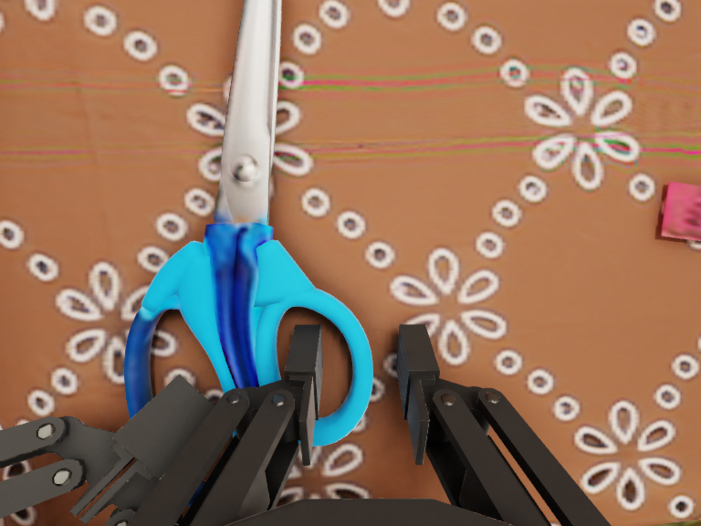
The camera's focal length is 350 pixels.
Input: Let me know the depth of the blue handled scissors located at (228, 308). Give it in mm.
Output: 101 mm.
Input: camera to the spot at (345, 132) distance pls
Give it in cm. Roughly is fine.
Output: It's 11 cm away.
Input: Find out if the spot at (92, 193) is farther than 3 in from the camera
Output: yes
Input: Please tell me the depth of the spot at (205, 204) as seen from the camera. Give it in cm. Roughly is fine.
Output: About 11 cm from the camera.
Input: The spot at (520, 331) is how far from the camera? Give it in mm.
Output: About 115 mm from the camera.
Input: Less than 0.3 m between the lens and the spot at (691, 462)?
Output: yes
